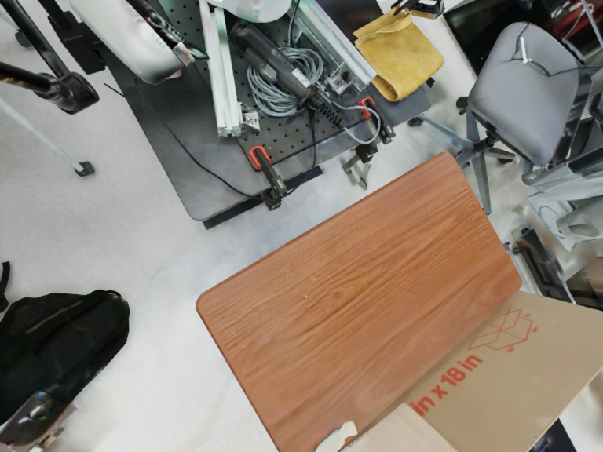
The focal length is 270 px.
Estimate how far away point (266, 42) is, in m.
0.500
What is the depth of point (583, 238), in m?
1.151
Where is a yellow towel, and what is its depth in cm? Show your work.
Location: (390, 55)
Endpoints: (372, 22), (419, 86)
Size in the image = sqrt((419 - 372)^2 + (86 - 22)^2) = 79 px
Real size ≈ 18.0 cm
Depth = focal length * real size / size in the image = 270 * 18.0 / 79 = 61.5 cm
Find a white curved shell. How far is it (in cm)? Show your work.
Location: (148, 32)
Endpoints: (116, 55), (155, 11)
Size in the image = sqrt((155 - 116)^2 + (55 - 11)^2) = 59 px
Real size ≈ 8.0 cm
Depth = focal length * real size / size in the image = 270 * 8.0 / 59 = 36.6 cm
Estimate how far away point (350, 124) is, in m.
0.579
